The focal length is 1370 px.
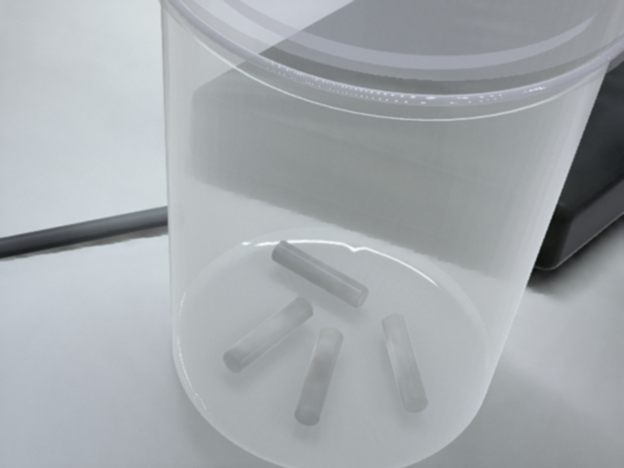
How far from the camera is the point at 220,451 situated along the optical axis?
354 millimetres

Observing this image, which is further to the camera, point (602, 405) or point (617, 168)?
point (617, 168)

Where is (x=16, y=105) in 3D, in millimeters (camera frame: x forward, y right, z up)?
(441, -95, 41)

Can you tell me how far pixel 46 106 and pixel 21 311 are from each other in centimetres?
8.8

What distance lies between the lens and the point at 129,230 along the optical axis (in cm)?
40.2

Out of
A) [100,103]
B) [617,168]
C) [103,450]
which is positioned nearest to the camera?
[103,450]

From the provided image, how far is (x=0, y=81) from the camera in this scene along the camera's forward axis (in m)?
0.449

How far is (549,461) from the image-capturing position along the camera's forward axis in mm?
361

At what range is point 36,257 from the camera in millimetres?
396

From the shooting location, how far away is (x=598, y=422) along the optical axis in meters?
0.372

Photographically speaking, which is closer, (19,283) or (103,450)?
(103,450)

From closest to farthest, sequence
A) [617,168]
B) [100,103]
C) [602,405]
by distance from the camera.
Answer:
[602,405]
[617,168]
[100,103]

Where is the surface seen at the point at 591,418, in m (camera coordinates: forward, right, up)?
(0.373, 0.076, -0.050)

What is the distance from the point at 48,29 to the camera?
1.544 feet

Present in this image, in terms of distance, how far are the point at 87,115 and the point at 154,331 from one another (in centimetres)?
9.4

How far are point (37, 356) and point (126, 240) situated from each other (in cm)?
5.0

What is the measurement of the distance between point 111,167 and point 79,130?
20mm

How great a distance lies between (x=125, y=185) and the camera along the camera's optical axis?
0.420 meters

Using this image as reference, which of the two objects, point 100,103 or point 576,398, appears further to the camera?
point 100,103

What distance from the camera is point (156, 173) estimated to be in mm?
425

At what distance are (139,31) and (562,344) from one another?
186 millimetres

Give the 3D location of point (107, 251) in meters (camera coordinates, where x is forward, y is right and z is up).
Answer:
(0.400, -0.060, -0.005)

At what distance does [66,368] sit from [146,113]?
108 millimetres
